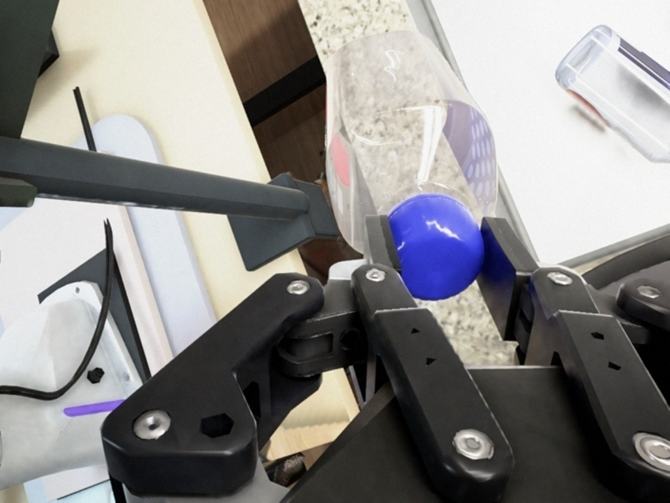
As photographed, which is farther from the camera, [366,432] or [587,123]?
[587,123]

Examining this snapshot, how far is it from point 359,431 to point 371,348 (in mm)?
23

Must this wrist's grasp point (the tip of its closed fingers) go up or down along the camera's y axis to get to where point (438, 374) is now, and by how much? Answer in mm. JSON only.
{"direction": "down", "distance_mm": 22}

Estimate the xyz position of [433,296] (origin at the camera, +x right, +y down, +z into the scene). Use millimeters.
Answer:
(31, 14, 166)

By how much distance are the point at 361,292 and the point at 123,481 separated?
5.9cm

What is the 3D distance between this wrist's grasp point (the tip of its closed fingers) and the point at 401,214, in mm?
17

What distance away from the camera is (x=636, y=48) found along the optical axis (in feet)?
1.602

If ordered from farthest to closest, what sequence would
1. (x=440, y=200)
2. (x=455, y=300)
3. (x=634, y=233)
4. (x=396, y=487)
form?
(x=634, y=233), (x=455, y=300), (x=440, y=200), (x=396, y=487)

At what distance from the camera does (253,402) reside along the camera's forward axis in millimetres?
107

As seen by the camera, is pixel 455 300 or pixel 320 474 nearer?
pixel 320 474

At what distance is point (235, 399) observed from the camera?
3.41 inches

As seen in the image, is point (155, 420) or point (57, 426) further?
point (57, 426)

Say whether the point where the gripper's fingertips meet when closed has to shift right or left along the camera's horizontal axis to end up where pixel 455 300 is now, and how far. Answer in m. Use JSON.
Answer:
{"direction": "right", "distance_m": 0.075}

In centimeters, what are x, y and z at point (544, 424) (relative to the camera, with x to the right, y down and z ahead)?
(3.4, 2.8, 8.6)

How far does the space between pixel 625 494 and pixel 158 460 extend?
0.218 feet

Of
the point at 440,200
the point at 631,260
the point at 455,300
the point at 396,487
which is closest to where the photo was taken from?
the point at 396,487

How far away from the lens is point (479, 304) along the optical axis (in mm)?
460

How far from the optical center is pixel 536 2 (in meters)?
0.585

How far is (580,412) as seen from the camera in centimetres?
8.9

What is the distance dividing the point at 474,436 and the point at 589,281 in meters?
0.200

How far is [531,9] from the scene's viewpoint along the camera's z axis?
58.8 cm

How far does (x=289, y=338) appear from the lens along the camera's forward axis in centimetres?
12.3

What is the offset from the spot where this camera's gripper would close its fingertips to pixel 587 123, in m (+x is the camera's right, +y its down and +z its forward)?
(0.235, -0.133, 0.387)

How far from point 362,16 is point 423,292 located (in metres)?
0.428

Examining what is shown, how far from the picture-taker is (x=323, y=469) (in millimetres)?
79

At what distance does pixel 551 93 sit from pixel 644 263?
394 millimetres

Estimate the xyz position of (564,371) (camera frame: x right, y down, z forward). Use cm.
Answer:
(4.3, 2.3, 10.0)
